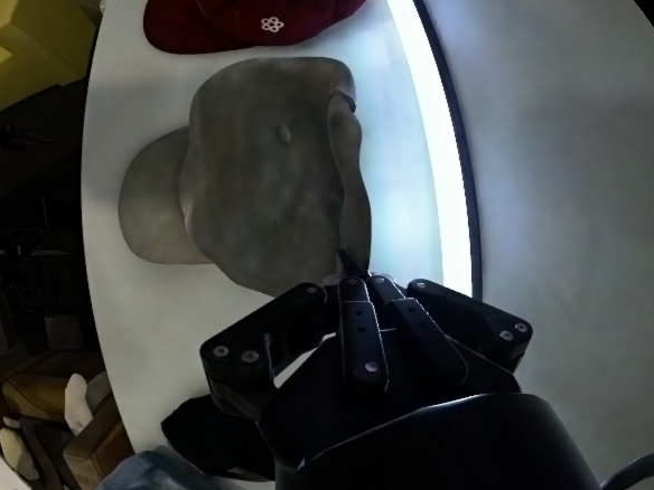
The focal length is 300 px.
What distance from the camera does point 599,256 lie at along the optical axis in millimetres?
139

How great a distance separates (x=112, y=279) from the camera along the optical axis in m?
0.26

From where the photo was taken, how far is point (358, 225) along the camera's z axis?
141mm

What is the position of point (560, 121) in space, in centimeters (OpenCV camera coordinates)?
(16.6, -8.9, 15.4)

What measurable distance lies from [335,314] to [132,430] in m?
0.35

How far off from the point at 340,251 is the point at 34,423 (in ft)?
3.67

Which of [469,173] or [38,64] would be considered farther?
[38,64]

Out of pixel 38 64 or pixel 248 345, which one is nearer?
pixel 248 345

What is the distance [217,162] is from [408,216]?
0.689ft

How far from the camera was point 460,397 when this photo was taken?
0.235 ft

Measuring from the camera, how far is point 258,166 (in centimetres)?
17.3

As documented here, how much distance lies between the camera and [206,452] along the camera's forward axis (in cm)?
24.8

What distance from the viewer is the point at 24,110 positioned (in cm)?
81.7

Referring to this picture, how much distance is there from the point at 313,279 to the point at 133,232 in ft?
0.55

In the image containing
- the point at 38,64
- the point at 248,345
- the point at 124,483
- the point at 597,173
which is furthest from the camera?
the point at 38,64

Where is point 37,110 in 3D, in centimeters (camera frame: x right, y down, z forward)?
(-134.3, -70.2, 83.8)

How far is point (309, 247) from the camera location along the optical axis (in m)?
0.19

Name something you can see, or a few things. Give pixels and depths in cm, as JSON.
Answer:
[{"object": "grey cap", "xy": [245, 201], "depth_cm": 16.6}]
